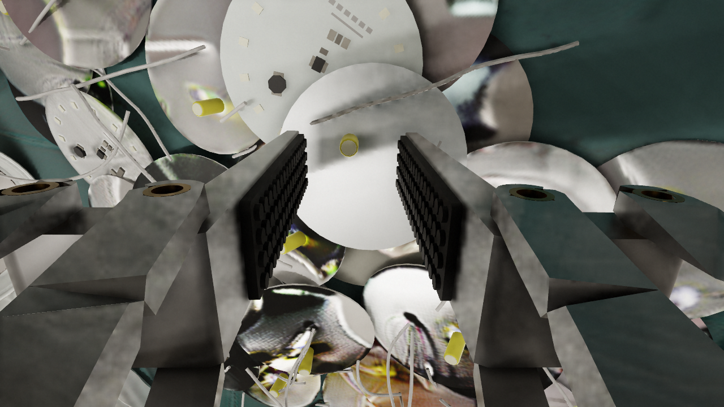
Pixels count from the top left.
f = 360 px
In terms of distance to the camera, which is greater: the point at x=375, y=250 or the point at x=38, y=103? the point at x=38, y=103
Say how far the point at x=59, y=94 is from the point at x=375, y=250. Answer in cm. 18.2 cm
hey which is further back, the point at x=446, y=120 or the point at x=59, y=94 the point at x=59, y=94
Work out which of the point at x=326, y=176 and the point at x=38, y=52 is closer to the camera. the point at x=326, y=176
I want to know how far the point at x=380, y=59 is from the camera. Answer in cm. 13.9 cm
